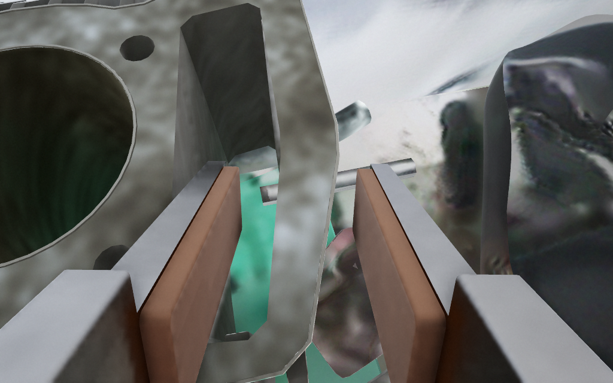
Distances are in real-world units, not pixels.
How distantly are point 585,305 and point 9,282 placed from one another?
16.0 cm

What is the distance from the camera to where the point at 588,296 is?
13.0 cm

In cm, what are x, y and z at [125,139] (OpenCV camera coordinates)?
(-6.1, -1.8, 13.0)

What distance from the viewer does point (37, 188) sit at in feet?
0.422

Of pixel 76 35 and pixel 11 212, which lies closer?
pixel 76 35

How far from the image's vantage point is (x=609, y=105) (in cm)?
16.2

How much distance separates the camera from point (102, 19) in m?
0.097

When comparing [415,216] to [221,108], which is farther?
[221,108]

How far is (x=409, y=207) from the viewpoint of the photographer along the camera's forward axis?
0.202 ft

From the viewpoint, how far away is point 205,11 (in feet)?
0.323

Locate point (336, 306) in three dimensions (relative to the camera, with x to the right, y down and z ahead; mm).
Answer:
(12, 44, 148)

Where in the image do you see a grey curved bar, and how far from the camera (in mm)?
[346, 121], 191 mm

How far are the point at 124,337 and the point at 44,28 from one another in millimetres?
94

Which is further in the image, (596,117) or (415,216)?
(596,117)

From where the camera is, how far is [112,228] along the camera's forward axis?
0.074 meters

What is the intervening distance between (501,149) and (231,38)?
0.394 feet

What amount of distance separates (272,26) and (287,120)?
0.029 m

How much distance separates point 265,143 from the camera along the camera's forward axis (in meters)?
0.163
